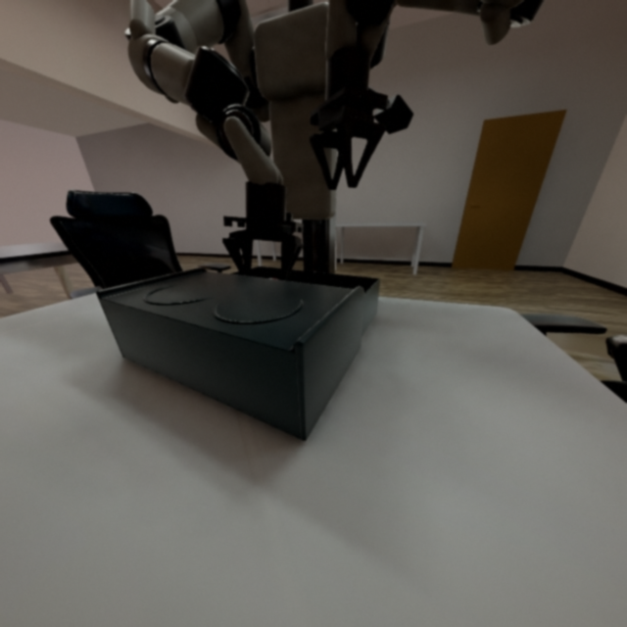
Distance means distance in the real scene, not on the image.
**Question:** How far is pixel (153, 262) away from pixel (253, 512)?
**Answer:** The segment joining pixel (153, 262) and pixel (253, 512) has a length of 1588 millimetres.

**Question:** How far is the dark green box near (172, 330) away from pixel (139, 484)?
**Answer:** The segment joining the dark green box near (172, 330) and pixel (139, 484) has a length of 104 millimetres.

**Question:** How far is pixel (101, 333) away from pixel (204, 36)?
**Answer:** The segment joining pixel (101, 333) and pixel (204, 36) has a length of 618 millimetres.

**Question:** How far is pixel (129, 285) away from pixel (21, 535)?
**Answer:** The segment joining pixel (129, 285) and pixel (21, 535) has a length of 208 millimetres.

